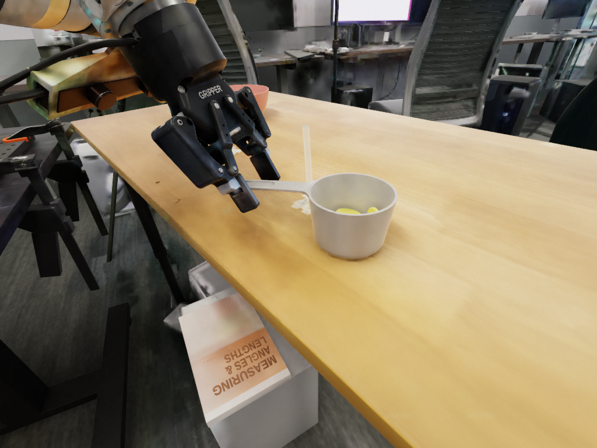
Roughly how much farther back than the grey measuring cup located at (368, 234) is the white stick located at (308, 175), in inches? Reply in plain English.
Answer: 3.7in.
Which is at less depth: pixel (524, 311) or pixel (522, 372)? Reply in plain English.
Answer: The closer one is pixel (522, 372).
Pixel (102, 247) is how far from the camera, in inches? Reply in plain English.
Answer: That's 60.8in.
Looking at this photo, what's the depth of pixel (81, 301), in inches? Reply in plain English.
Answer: 48.7in, roughly.
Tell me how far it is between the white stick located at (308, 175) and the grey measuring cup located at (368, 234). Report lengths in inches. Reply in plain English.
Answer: Close to 5.0in.
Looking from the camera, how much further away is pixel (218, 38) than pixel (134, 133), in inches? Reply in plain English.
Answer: It's 17.4in deeper.
